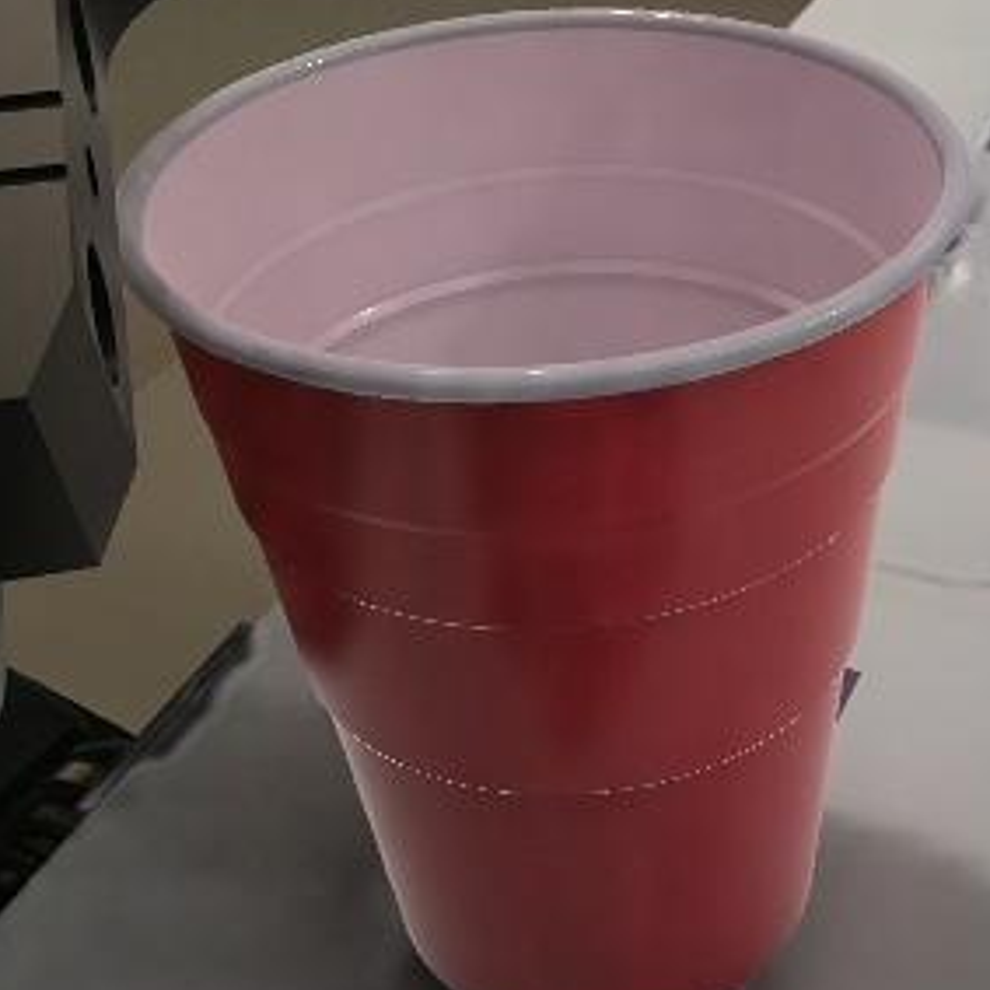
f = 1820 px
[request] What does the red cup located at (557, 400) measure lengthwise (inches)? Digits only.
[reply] 4.6
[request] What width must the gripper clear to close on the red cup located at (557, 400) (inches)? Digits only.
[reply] 3.0
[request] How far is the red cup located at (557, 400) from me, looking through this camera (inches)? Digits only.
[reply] 6.5
